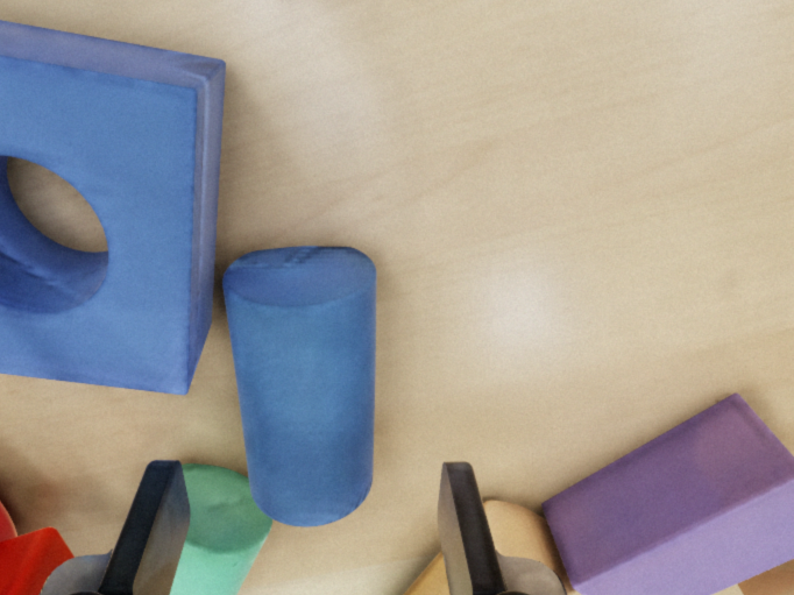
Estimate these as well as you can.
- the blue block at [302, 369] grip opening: 38 mm
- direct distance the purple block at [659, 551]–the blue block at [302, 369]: 129 mm
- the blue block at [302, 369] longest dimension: 83 mm
